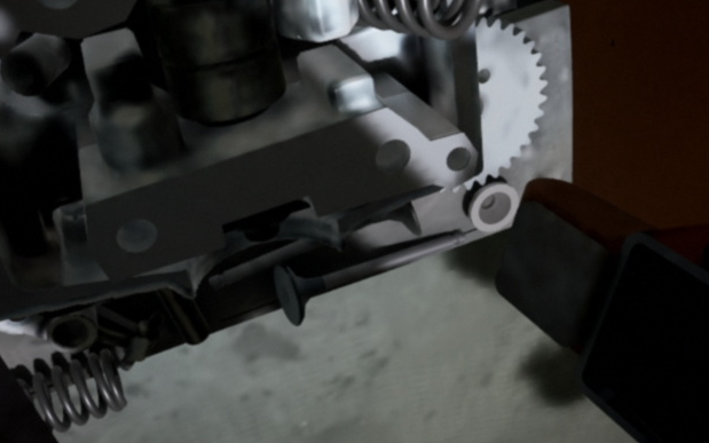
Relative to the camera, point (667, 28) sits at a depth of 402 millimetres.
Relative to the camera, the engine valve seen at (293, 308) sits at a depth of 280 millimetres.
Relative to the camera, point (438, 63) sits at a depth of 202 millimetres.
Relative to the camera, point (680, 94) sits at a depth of 409 millimetres.
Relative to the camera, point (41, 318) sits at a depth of 246 millimetres.
